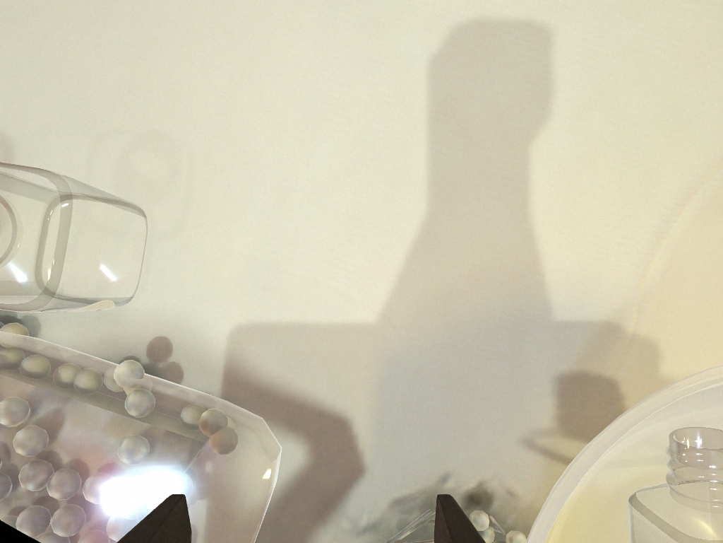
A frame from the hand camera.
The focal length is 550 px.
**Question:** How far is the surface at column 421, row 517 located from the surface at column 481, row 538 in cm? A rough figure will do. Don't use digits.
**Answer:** four centimetres

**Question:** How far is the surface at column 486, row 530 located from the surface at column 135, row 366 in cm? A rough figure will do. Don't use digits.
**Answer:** ten centimetres

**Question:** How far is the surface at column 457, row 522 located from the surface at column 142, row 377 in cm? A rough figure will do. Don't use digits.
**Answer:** eight centimetres

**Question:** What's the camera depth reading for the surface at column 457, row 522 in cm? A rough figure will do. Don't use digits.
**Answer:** eleven centimetres

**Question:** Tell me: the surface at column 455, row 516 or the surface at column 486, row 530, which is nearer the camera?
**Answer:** the surface at column 455, row 516

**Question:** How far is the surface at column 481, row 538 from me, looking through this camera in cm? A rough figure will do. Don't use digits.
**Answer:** ten centimetres

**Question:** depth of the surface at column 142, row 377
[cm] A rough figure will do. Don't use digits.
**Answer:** fourteen centimetres

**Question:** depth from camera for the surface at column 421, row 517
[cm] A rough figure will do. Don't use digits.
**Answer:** fourteen centimetres

